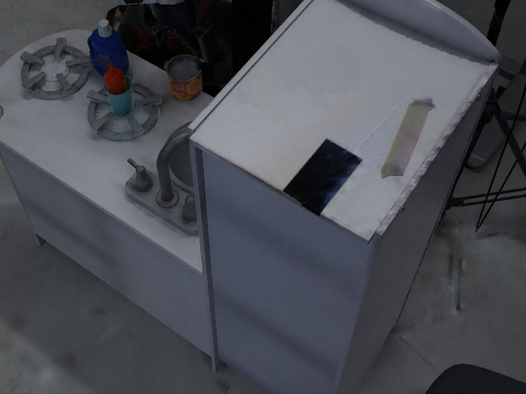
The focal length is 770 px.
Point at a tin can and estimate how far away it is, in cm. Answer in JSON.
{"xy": [186, 87], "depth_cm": 138.6}
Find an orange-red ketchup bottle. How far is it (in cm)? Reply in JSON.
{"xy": [118, 80], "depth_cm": 131.8}
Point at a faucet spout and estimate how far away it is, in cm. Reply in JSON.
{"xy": [165, 176], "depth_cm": 120.4}
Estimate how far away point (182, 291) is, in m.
1.357
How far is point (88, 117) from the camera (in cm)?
139.1
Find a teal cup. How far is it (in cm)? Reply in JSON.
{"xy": [119, 108], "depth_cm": 136.4}
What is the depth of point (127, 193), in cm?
129.0
